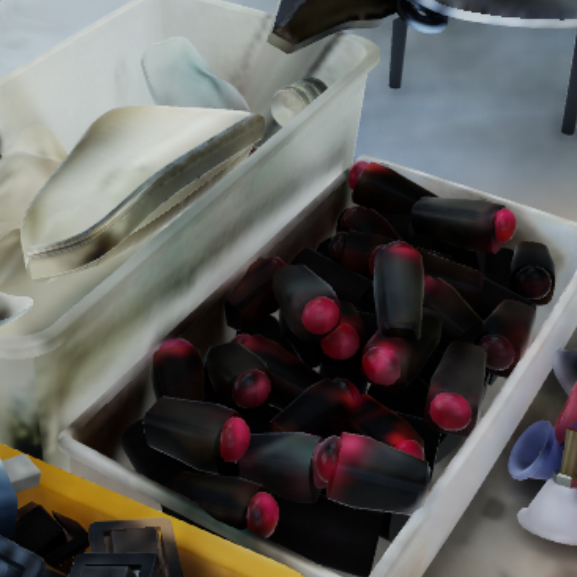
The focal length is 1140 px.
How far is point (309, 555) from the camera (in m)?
0.32
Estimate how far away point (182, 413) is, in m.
0.33
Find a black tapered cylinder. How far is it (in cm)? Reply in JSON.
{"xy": [393, 259], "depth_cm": 37.9}
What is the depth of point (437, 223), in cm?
42.3
